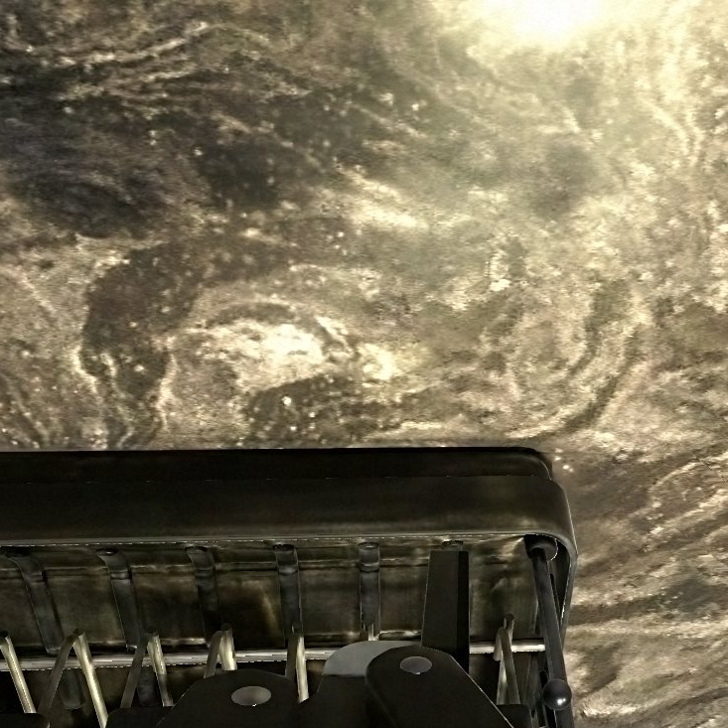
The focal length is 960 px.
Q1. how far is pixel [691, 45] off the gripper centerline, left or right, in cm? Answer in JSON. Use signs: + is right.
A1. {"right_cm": 3.5}

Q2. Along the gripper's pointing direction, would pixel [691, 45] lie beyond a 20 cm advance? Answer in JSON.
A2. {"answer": false}

